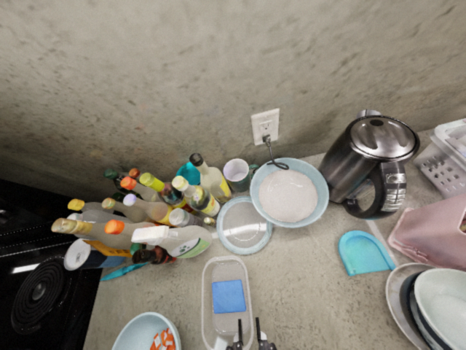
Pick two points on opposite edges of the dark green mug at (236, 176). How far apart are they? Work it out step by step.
Actual span ~ 10.8 cm
Edges: (231, 187), (244, 161)
Apparent span = sqrt((244 - 231)**2 + (187 - 161)**2) = 29 px
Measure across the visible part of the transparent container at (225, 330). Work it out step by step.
Actual span ~ 12.9 cm
Edges: (201, 302), (251, 302)
Apparent span = 251 - 201 = 50 px
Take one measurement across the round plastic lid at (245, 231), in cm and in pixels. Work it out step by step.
Actual span ~ 18.7 cm
Edges: (224, 205), (260, 249)
Apparent span = sqrt((260 - 224)**2 + (249 - 205)**2) = 57 px
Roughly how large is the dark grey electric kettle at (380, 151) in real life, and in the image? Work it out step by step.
Actual span ~ 24.2 cm
Edges: (345, 209), (400, 120)
Apparent span = sqrt((400 - 345)**2 + (209 - 120)**2) = 105 px
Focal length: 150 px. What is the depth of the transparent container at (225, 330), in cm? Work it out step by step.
Depth = focal length * actual span / apparent span = 150 * 12.9 / 50 = 38.7 cm
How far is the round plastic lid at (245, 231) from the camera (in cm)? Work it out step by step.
Depth = focal length * actual span / apparent span = 150 * 18.7 / 57 = 49.2 cm
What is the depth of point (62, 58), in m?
0.24
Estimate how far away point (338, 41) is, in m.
0.27
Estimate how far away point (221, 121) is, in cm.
38.5
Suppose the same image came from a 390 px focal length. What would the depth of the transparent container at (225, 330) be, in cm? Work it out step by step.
Depth = focal length * actual span / apparent span = 390 * 12.9 / 50 = 100.6 cm
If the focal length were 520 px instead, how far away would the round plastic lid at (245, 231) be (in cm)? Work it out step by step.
Depth = focal length * actual span / apparent span = 520 * 18.7 / 57 = 170.6 cm
